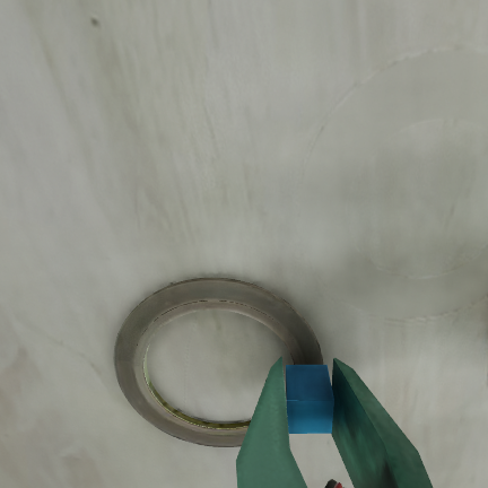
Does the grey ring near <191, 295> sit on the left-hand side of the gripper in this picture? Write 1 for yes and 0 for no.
1
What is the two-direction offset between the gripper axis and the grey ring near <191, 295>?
left: 4.5 cm, then up: 4.2 cm
